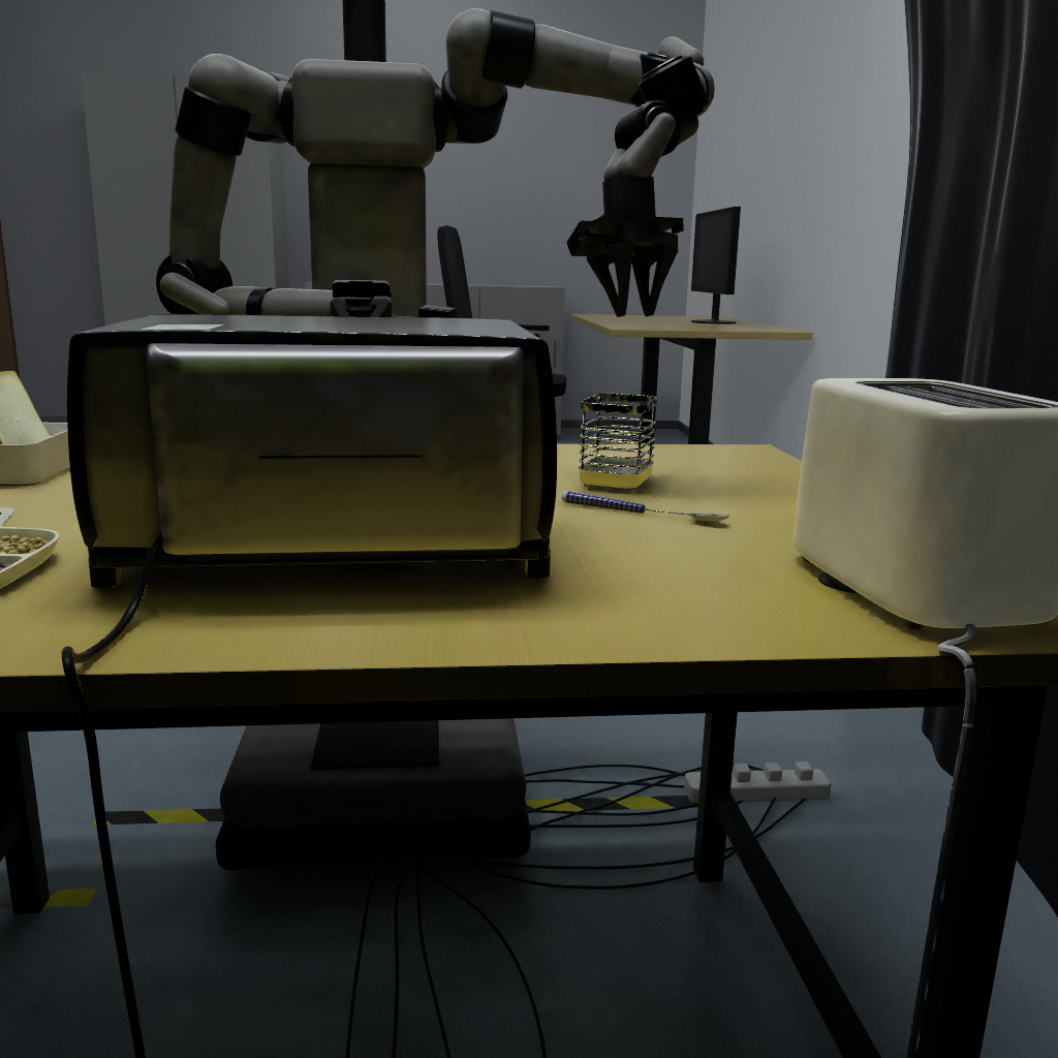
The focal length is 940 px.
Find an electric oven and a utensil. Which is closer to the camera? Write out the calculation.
Electric oven: at (245, 475), depth ≈ 70.1 cm
Utensil: at (610, 503), depth ≈ 102.3 cm
Compare the depths: 70.1 < 102.3
Closer: electric oven
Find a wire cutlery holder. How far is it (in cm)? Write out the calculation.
Position in the image: (631, 474)
Opposite edges: (581, 439), (652, 443)
Apparent size = √((652 − 581)² + (443 − 439)²) = 71 px
Real size ≈ 8.8 cm
Depth = focal length × real size / apparent size = 940 × 8.8 / 71 = 116.5 cm
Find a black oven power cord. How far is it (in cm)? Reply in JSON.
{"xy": [107, 861], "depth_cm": 60.2}
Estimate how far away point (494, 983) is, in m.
1.30
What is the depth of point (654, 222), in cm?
101.9
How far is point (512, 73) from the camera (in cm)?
127.8
